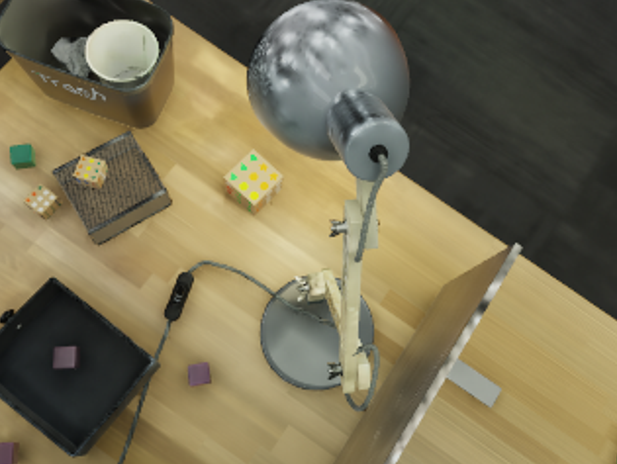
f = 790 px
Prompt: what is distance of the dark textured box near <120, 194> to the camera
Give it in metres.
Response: About 1.030 m from the camera.

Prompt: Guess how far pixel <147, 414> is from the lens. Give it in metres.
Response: Around 1.031 m.

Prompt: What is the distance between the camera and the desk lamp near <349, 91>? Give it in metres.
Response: 0.648 m, roughly.

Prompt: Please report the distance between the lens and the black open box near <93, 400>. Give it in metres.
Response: I'd say 1.020 m.

